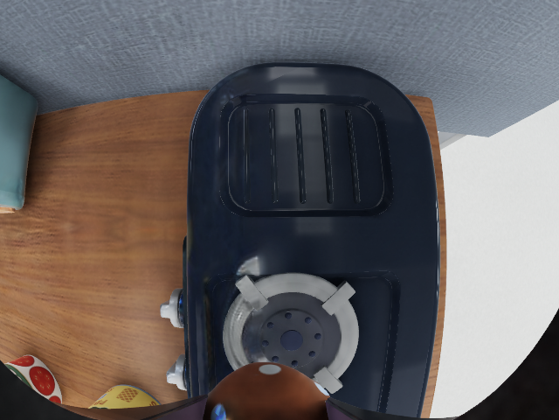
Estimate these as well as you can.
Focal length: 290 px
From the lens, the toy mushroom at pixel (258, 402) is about 8.0 centimetres away.
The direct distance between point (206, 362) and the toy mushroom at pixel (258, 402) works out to 8.7 centimetres.
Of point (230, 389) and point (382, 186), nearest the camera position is point (230, 389).
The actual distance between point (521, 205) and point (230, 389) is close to 129.6 centimetres.
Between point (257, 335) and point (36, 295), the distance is 22.1 centimetres.
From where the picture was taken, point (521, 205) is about 90.0 centimetres away.
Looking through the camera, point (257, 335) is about 15.5 centimetres away.
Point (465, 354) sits 84.4 centimetres from the camera.
